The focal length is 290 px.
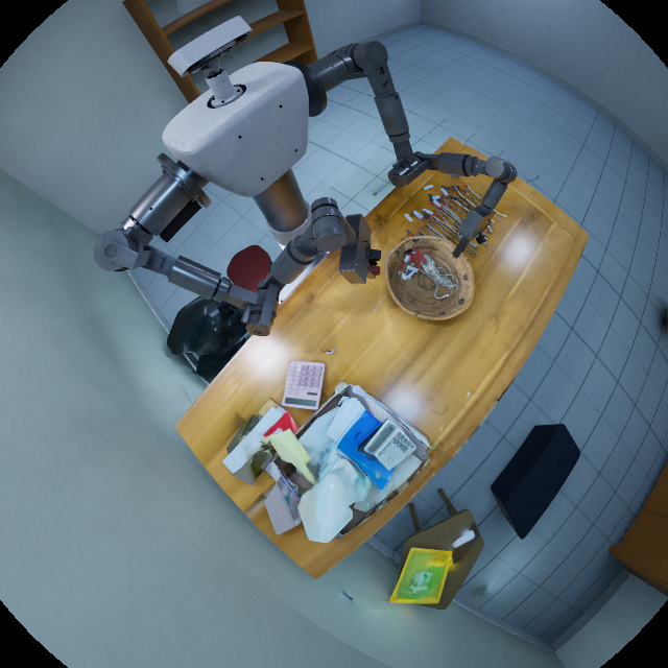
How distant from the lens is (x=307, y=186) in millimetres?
1980

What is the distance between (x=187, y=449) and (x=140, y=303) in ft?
4.237

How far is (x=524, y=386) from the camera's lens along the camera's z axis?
58.66 inches

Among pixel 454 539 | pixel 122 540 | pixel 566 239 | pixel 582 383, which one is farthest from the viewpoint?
pixel 582 383

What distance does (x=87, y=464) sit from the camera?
526 mm

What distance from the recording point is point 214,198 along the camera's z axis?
2.101m

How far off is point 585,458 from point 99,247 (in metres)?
2.498

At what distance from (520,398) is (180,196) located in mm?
1855

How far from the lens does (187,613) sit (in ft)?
1.264

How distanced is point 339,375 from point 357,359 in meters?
0.073

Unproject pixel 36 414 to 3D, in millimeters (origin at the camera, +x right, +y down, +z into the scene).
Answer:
(-789, 214, 470)

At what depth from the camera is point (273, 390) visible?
92.5cm

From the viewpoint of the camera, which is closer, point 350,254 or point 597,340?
point 350,254

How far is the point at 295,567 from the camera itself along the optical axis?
81.3 centimetres

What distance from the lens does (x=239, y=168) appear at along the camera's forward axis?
52.9 cm

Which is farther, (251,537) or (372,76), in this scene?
(251,537)

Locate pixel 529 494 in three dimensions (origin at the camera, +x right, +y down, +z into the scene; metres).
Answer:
(0.998, 0.817, 1.111)
